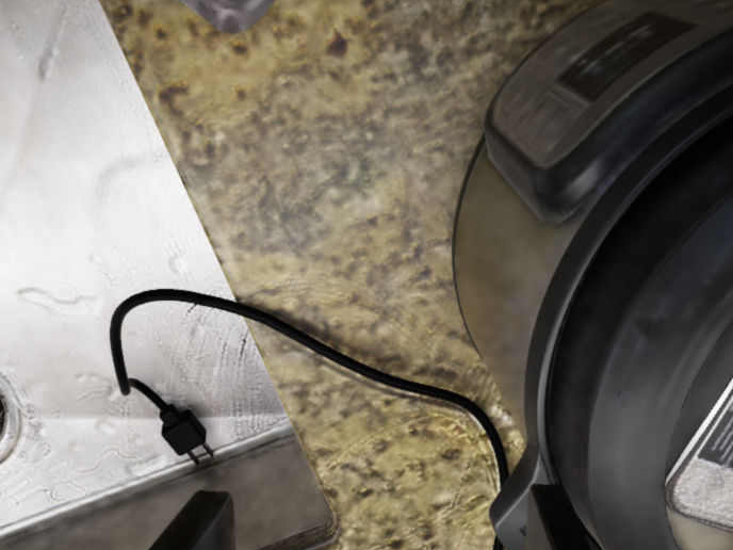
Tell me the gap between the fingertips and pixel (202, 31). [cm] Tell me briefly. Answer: Right now, pixel (202, 31) is 31.7 cm from the gripper tips.
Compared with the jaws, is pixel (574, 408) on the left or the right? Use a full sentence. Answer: Horizontally, pixel (574, 408) is offset from the gripper to the right.
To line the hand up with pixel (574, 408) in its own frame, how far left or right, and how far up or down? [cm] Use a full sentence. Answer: Move the gripper 6.2 cm to the right and 3.3 cm down.
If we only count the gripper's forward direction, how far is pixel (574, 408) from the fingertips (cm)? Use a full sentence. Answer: Projected onto the approach axis, the distance from the fingertips to pixel (574, 408) comes to 11.8 cm.
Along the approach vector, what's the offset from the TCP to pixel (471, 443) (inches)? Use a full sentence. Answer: Along the tool axis, pixel (471, 443) sits beyond the tool tip by 13.4 in.
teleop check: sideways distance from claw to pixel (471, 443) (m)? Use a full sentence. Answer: Lining my fingers up with pixel (471, 443) takes a sideways move of 0.044 m to the right.
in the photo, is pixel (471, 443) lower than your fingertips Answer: No.
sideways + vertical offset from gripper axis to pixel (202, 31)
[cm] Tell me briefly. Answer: Go 9.2 cm to the left and 8.1 cm up.
